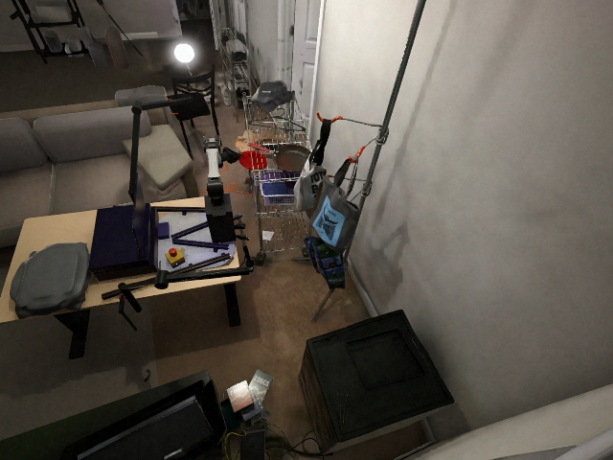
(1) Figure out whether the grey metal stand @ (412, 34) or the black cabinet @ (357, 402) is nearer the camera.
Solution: The grey metal stand is in front.
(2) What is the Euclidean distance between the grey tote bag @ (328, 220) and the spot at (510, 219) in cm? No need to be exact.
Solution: ~82 centimetres
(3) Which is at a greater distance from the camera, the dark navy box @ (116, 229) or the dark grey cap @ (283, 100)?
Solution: The dark grey cap is more distant.
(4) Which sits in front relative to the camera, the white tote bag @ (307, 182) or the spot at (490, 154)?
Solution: The spot at (490, 154), by the look of it.
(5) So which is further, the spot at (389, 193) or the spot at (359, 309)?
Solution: It's the spot at (359, 309).
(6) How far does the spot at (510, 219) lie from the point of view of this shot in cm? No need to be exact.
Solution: Its depth is about 125 centimetres.
